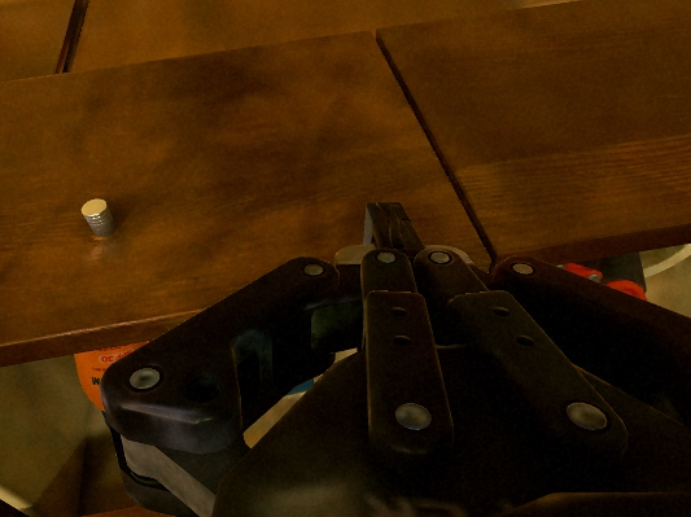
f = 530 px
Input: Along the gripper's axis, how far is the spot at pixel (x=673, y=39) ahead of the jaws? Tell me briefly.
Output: About 20.4 cm.
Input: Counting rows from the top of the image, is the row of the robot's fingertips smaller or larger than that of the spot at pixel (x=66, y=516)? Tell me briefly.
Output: The row number is smaller for the robot's fingertips.
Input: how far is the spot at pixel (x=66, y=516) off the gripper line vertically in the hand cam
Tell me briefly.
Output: Approximately 34.5 cm down.
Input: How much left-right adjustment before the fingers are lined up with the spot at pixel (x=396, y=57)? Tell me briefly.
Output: 4.3 cm to the right, more or less.
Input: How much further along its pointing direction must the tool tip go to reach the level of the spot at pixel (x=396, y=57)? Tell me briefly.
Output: 21.3 cm more.
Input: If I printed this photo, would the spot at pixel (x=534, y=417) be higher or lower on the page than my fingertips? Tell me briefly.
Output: In the photo, the spot at pixel (x=534, y=417) appears lower than the fingertips.
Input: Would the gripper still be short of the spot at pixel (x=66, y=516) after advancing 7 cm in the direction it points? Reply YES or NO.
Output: YES.
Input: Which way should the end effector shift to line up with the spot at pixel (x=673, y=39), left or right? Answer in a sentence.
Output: It's right for the spot at pixel (x=673, y=39).
